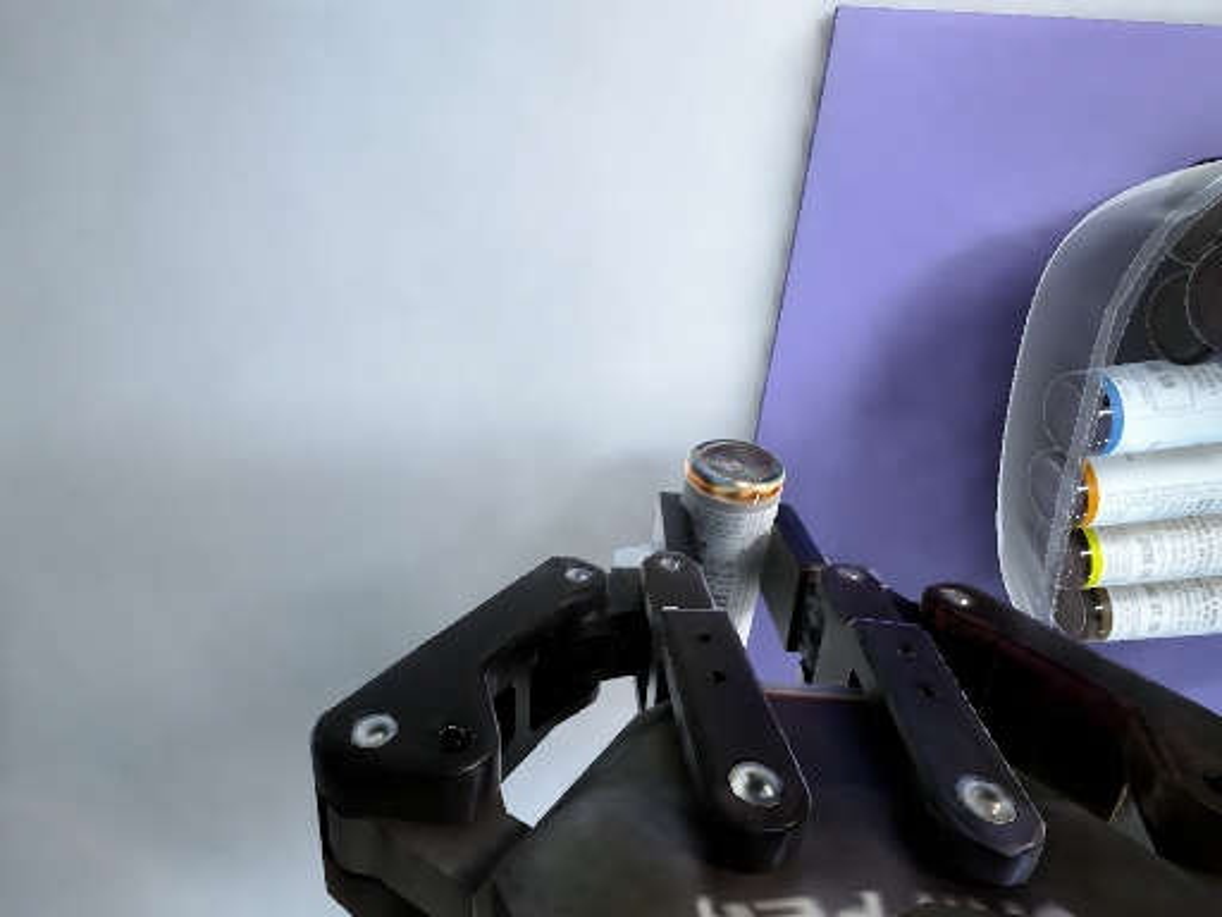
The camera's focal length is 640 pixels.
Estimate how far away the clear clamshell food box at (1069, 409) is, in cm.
16.7
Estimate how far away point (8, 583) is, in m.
0.242
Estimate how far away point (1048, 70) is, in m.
0.147
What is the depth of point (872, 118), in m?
0.152
